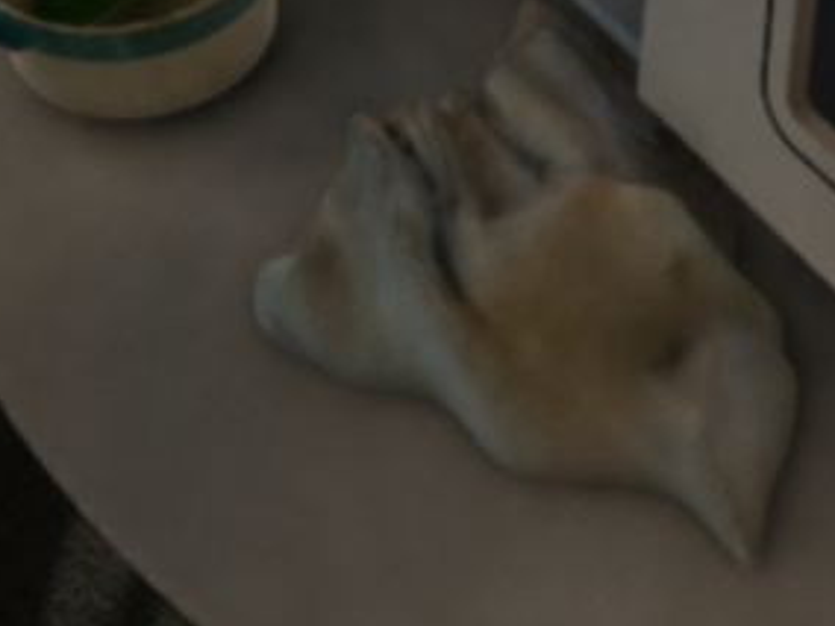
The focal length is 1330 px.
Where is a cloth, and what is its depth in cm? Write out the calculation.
Pixel: (618, 280)
Endpoints: (350, 140), (796, 382)
Size in the image = √((796 − 350)² + (382 − 140)²) = 507 px
True size ≈ 18.5 cm
Depth = focal length × true size / size in the image = 1330 × 18.5 / 507 = 48.5 cm
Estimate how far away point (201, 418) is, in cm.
48.0
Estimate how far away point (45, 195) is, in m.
0.550
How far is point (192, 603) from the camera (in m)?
0.433
